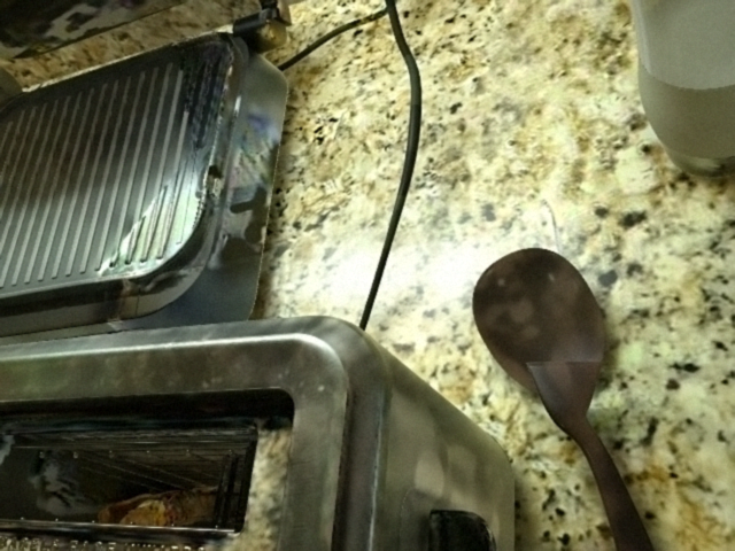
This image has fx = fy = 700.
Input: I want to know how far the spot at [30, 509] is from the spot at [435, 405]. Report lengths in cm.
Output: Approx. 21.3 centimeters
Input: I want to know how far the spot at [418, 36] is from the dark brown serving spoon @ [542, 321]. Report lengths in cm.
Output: Approx. 29.7 centimeters
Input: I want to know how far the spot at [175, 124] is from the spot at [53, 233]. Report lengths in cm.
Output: Approx. 12.8 centimeters
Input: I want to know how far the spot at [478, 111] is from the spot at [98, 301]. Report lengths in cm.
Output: Approx. 31.6 centimeters
